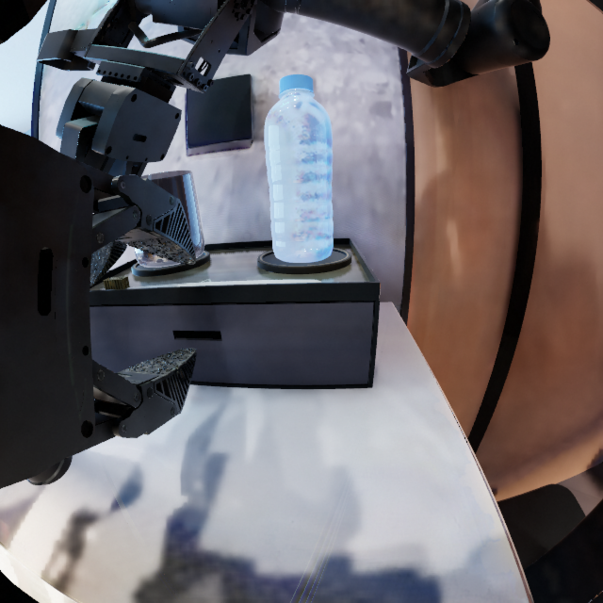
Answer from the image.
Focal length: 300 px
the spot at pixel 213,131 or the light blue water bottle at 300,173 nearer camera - the light blue water bottle at 300,173
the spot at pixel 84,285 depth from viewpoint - 6.6 cm
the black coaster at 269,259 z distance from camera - 27.4 cm
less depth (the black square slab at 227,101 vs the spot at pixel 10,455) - the spot at pixel 10,455
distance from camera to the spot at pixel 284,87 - 20.8 cm
